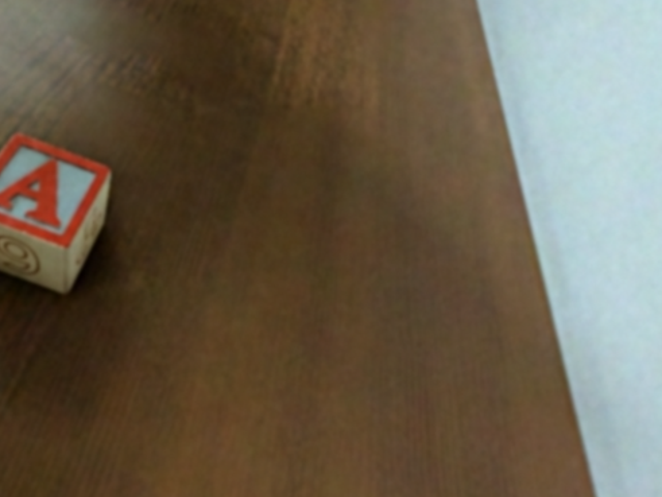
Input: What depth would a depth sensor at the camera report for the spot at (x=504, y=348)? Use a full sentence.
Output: From where the picture was taken, the spot at (x=504, y=348) is about 20.1 centimetres away.
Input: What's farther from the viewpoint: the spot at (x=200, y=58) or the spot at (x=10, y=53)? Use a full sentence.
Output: Between the spot at (x=200, y=58) and the spot at (x=10, y=53), the one lying at greater depth is the spot at (x=200, y=58).
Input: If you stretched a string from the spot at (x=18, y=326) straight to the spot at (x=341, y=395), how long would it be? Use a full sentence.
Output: A string stretched from the spot at (x=18, y=326) to the spot at (x=341, y=395) would measure 10.3 centimetres.
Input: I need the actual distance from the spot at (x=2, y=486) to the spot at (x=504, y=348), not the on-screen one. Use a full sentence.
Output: The distance of the spot at (x=2, y=486) from the spot at (x=504, y=348) is about 17.7 centimetres.
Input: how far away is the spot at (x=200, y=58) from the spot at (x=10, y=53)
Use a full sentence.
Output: The segment joining the spot at (x=10, y=53) and the spot at (x=200, y=58) has a length of 8.6 centimetres.
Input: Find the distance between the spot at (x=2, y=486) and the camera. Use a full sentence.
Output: Looking through the camera, the spot at (x=2, y=486) is about 9.4 centimetres away.
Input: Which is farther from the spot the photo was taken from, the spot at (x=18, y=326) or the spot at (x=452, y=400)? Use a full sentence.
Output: When the spot at (x=18, y=326) and the spot at (x=452, y=400) are compared by camera distance, the farther is the spot at (x=452, y=400).
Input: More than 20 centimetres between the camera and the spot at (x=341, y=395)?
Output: Nope
